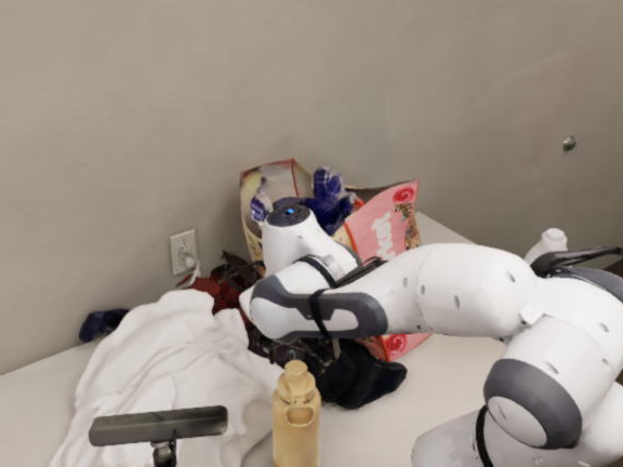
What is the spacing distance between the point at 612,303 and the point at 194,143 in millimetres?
1151

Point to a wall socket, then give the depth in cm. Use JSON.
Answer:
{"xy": [184, 248], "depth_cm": 178.2}

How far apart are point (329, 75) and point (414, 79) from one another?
1.066 ft

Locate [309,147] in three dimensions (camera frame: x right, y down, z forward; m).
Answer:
(-0.004, -0.233, 1.911)

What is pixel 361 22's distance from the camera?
6.008 feet

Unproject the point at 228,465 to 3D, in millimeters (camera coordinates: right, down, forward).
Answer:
(-163, 458, 1395)

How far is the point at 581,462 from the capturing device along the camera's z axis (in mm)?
792

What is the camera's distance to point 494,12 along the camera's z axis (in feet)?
6.98

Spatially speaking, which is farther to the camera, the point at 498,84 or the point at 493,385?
the point at 498,84

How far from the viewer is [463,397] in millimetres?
1584

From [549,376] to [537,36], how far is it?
6.118 ft

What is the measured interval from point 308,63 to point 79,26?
0.59 m

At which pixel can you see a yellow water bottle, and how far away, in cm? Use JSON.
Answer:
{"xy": [288, 419], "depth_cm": 126.4}

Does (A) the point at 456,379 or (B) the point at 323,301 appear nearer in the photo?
(B) the point at 323,301

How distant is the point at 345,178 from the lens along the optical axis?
204.8 cm

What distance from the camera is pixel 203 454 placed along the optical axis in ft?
4.47

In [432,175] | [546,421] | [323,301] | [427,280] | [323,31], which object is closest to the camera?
[546,421]

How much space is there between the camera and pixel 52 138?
146.9cm

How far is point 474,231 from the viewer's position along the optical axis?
8.464ft
